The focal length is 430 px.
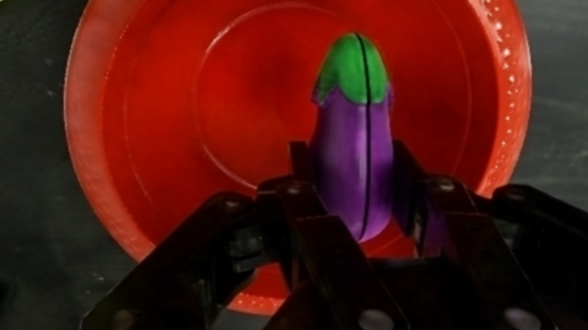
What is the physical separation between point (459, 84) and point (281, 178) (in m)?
0.08

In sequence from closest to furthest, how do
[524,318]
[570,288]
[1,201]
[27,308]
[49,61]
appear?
[524,318] → [570,288] → [49,61] → [1,201] → [27,308]

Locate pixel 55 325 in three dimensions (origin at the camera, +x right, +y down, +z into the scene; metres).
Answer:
(-0.147, 0.099, 0.256)

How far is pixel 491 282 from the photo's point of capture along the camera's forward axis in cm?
8.5

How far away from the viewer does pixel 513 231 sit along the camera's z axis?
0.406 feet

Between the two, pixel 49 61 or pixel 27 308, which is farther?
pixel 27 308

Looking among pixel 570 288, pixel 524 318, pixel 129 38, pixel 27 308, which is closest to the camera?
pixel 524 318

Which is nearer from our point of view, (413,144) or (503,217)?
(503,217)

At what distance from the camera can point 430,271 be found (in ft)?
0.32

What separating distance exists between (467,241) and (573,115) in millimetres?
171

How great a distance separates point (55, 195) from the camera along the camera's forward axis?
0.715 ft

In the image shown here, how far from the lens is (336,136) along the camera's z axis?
0.15 m

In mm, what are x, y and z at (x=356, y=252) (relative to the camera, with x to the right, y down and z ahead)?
(13, 19, 92)

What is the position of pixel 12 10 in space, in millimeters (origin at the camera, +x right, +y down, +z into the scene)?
(-122, -67, 178)

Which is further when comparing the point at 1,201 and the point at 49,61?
the point at 1,201

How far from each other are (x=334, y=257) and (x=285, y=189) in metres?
0.04

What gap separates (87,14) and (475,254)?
135mm

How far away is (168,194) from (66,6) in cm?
9.3

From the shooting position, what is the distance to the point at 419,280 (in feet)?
0.31

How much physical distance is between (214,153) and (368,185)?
94 millimetres

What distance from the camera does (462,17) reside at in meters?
0.15

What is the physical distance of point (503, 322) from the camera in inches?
2.97

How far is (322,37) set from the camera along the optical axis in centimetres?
19.4
